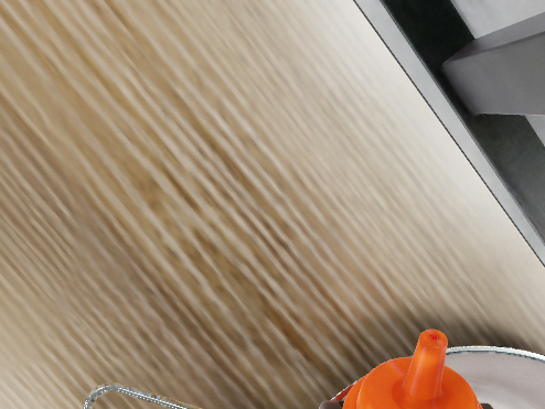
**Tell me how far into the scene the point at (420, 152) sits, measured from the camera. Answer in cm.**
Approx. 21.5 centimetres

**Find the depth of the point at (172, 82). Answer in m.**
Approx. 0.213 metres

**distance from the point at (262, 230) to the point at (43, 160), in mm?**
Approx. 77 millimetres

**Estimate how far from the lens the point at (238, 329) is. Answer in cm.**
Approx. 22.5 centimetres

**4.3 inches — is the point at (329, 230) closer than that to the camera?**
No

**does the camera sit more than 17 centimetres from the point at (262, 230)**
Yes

